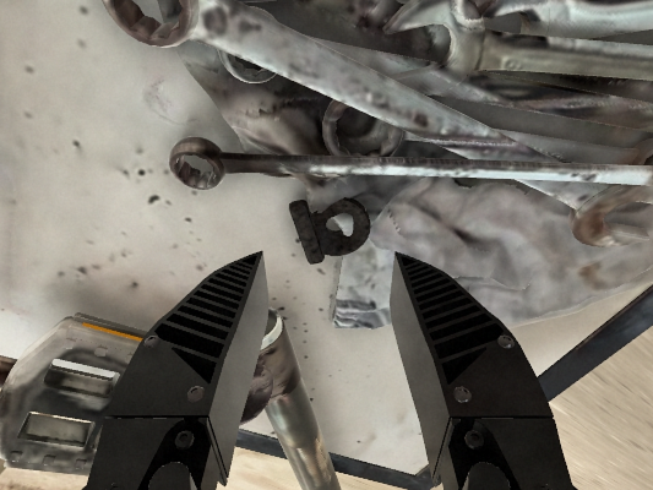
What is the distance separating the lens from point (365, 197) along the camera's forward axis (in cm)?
17.2

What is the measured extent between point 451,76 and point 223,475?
139mm

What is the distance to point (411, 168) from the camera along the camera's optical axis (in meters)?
0.152

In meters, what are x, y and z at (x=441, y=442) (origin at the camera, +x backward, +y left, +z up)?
(-0.088, -0.026, -0.045)

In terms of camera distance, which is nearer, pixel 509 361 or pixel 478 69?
pixel 509 361

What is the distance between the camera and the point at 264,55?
0.127 metres

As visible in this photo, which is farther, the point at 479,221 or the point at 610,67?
the point at 479,221

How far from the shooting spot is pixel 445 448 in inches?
3.37

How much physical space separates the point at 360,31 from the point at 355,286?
0.115m

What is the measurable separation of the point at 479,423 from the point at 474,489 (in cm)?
1.4

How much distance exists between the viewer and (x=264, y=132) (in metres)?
0.151

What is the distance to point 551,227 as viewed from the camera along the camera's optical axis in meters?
0.180

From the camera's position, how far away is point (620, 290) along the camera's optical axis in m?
0.203

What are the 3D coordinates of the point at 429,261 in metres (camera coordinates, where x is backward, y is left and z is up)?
(-0.190, -0.050, -0.008)

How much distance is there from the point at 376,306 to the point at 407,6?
0.134 metres

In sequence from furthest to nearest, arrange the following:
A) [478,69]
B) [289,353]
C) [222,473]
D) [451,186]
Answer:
[289,353]
[451,186]
[478,69]
[222,473]

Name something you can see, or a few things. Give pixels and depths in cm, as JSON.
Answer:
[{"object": "large silver combination wrench", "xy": [411, 114], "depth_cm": 13.9}, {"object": "dark clamp", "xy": [317, 244], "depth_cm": 18.1}]

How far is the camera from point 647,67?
0.137 m
